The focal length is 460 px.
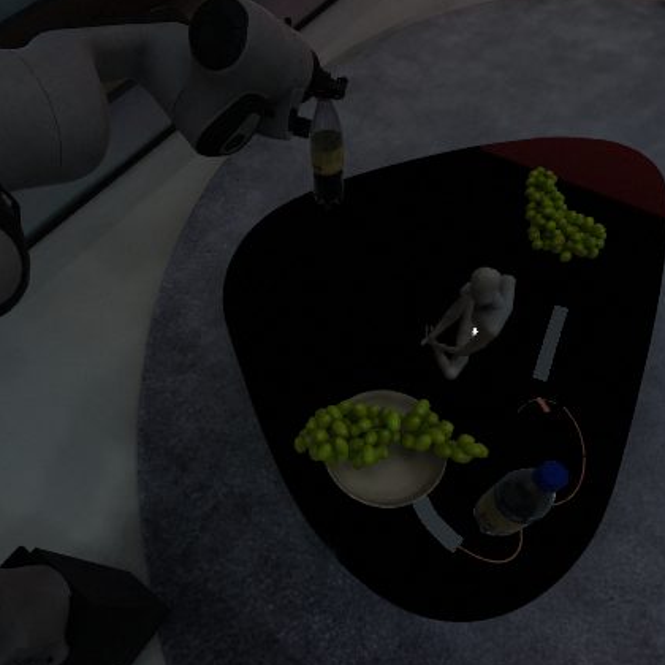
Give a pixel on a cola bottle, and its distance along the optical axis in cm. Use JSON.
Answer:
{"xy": [326, 174], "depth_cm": 94.4}

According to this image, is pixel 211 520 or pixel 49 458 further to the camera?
pixel 49 458

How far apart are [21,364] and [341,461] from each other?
1.122m

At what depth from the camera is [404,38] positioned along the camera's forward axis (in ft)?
7.173

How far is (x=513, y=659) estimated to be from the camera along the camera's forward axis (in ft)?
2.904

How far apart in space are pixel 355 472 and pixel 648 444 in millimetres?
836

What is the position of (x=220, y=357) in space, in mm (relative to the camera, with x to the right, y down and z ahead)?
(-325, 82, 1302)

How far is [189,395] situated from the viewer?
1.234 m

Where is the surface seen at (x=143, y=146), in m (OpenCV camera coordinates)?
(-0.715, -0.670, 1.790)

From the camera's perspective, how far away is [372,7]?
2355mm

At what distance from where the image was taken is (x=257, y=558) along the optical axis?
993 mm

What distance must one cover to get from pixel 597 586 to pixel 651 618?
0.358 feet

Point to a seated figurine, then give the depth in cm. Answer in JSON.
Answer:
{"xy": [483, 295], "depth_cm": 69.0}

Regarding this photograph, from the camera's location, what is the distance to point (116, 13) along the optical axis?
180.6 centimetres

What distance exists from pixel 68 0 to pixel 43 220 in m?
0.729

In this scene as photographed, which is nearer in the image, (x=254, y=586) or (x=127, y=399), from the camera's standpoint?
(x=254, y=586)

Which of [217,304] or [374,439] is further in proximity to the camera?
[217,304]

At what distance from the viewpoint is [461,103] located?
1.922m

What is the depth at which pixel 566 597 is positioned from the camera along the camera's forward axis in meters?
0.952
